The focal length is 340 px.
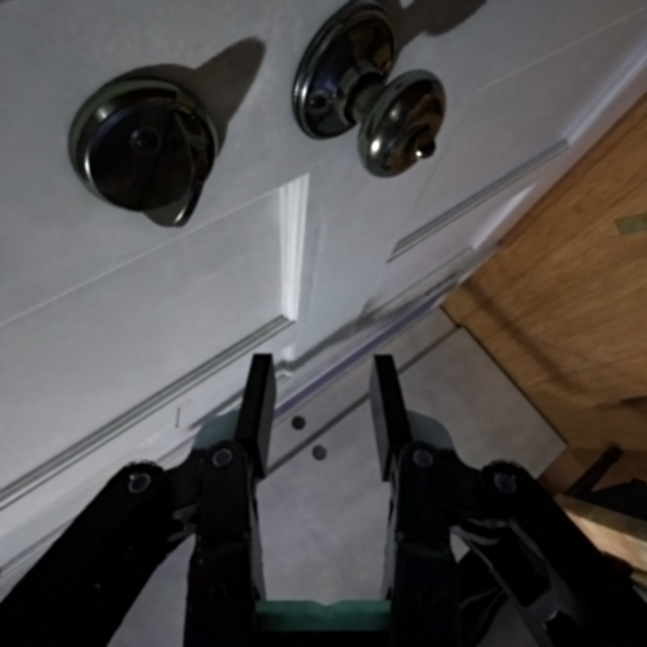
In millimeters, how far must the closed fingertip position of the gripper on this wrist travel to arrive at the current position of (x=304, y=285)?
282

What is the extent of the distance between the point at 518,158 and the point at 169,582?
160.7 cm

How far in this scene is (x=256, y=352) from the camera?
0.502 metres

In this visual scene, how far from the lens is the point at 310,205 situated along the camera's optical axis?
0.896 feet

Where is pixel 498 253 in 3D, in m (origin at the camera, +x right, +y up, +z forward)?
(0.661, 0.263, 1.289)

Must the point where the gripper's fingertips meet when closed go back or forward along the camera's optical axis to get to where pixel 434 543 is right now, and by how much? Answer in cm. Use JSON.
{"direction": "back", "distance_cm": 6.1}

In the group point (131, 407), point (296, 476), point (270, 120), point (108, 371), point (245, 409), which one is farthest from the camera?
point (296, 476)

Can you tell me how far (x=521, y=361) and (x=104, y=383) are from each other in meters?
1.590

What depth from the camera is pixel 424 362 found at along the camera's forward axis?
1595mm

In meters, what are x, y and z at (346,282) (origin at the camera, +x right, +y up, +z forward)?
(0.034, 0.060, 0.501)

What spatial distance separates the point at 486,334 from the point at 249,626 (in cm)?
171.2

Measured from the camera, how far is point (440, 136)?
31.4 centimetres

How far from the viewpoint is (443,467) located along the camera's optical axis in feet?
0.280

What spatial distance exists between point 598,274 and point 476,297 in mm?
501

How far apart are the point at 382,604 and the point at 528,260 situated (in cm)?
136.5

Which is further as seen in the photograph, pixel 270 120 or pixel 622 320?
pixel 622 320

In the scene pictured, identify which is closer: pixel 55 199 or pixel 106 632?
pixel 106 632

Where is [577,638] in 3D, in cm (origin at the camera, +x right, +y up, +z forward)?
(5.5, -6.8, 7.4)

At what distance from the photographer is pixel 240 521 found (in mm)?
75

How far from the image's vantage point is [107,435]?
415 millimetres

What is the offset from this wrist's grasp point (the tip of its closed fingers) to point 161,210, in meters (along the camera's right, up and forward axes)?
(-0.074, 0.069, 0.024)

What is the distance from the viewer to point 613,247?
879mm

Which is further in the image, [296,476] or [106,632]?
[296,476]

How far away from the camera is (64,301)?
21.7 centimetres

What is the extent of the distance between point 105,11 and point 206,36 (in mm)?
35

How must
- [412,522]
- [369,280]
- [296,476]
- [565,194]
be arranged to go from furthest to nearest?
[296,476], [565,194], [369,280], [412,522]

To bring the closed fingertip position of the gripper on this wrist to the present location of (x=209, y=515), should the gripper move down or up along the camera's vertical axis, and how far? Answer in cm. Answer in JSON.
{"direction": "down", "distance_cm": 2.5}
